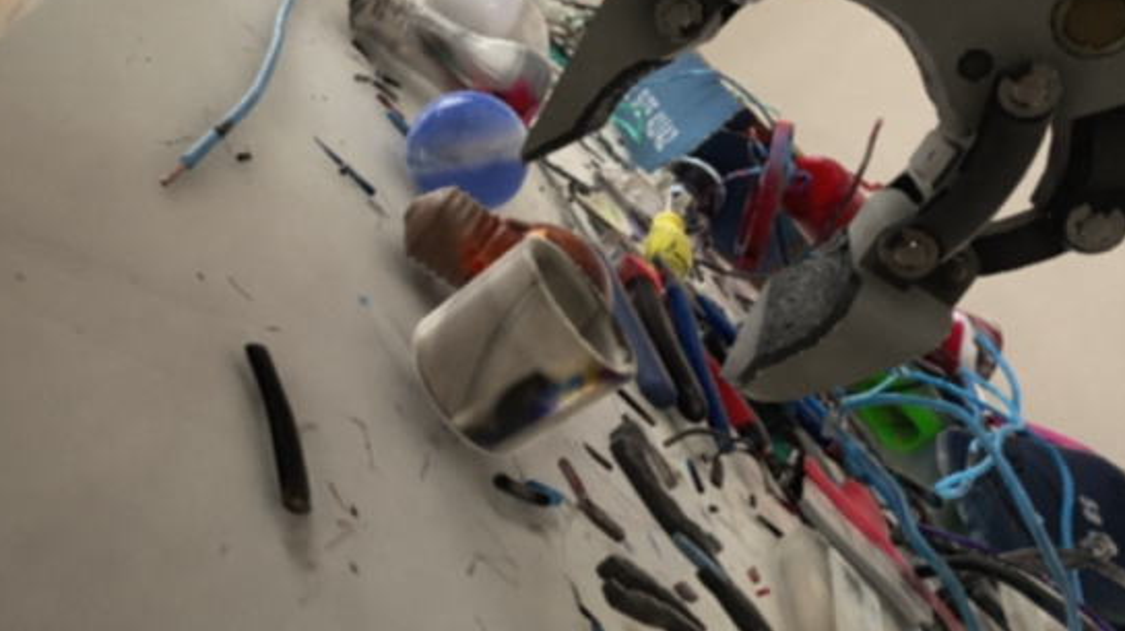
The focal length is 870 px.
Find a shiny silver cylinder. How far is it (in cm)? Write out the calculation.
Pixel: (475, 357)
Edge pixels: (470, 281), (565, 422)
Span in pixels = √((565 − 470)² + (422 − 281)²) = 170 px
Actual span ≈ 3.9 cm
Depth = focal length × actual span ÷ span in pixels = 870 × 3.9 ÷ 170 = 20.0 cm
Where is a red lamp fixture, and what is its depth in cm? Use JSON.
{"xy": [816, 178], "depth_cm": 63.1}
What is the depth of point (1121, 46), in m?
0.14
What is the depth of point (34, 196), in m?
0.16
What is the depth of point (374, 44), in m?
0.43
